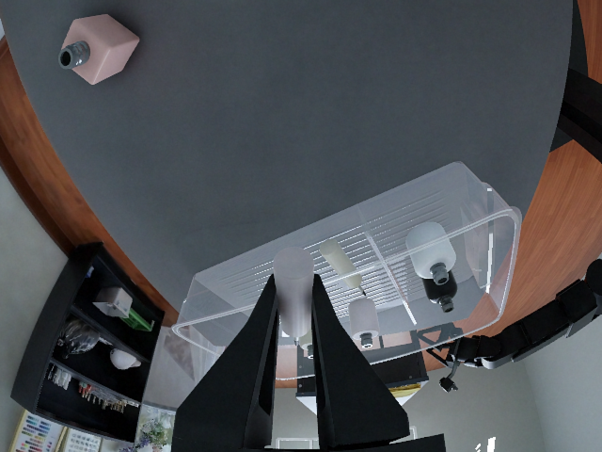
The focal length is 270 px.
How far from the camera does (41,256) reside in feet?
3.449

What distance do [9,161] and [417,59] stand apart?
1.830m

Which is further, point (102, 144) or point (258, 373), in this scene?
point (102, 144)

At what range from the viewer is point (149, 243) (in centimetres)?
22.1

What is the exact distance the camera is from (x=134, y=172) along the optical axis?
0.555 feet

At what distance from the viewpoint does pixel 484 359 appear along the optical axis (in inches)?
16.60

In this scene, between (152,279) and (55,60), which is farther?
(152,279)

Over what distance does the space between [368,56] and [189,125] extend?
0.365ft

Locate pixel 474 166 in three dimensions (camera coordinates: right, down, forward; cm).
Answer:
(12.7, -4.4, 16.6)

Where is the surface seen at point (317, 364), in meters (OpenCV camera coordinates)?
(0.007, 0.059, 0.105)

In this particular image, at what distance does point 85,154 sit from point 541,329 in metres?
0.747

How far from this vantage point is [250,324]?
87mm

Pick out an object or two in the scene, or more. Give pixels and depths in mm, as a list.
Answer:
- pale pink brush cap [297, 317]: 117 mm
- pale pink bottle [369, 325]: 251 mm
- bookcase [63, 298]: 1011 mm
- pink square bottle [90, 40]: 79 mm

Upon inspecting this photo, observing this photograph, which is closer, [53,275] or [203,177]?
[203,177]

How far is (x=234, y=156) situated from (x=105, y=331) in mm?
1633

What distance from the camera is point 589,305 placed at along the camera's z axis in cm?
30.7

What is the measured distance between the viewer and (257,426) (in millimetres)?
65

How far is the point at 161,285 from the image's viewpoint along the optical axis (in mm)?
269
